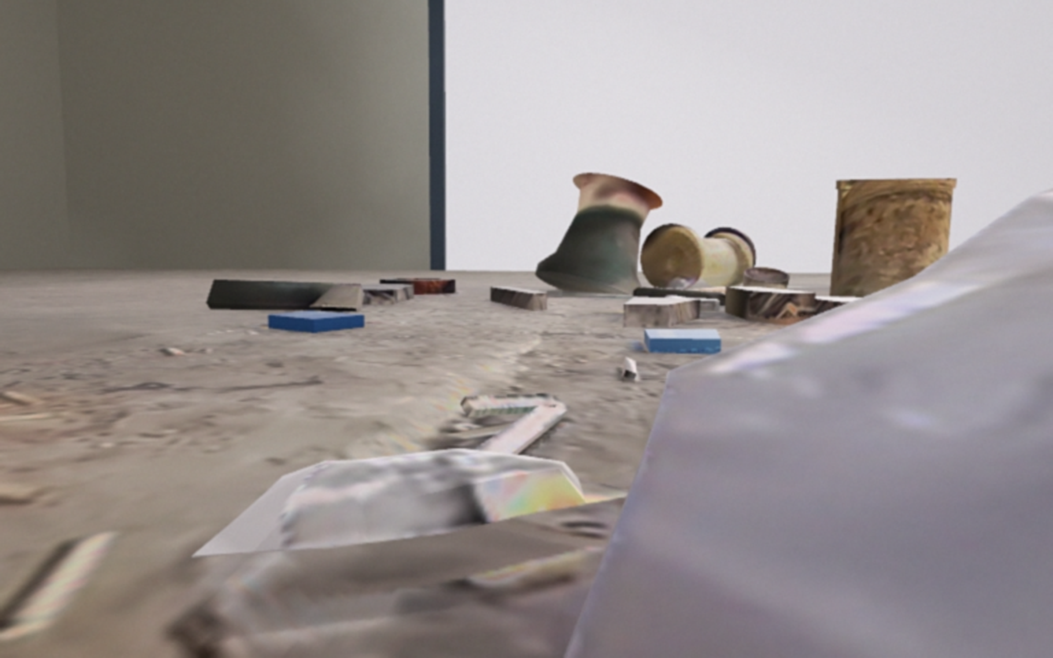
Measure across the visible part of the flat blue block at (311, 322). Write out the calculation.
Physical size ≈ 7.9 cm
Endpoints: (268, 322), (364, 322)
Size in pixels = 364 - 268 = 96 px
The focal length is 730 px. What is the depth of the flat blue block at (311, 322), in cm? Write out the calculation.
Distance from the camera = focal length × physical size / size in pixels = 730 × 7.9 / 96 = 60.1 cm
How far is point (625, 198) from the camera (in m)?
1.234
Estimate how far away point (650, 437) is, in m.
0.134
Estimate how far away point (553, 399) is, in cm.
27.1
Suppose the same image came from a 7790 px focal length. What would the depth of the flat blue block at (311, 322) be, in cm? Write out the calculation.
Distance from the camera = focal length × physical size / size in pixels = 7790 × 7.9 / 96 = 641.1 cm
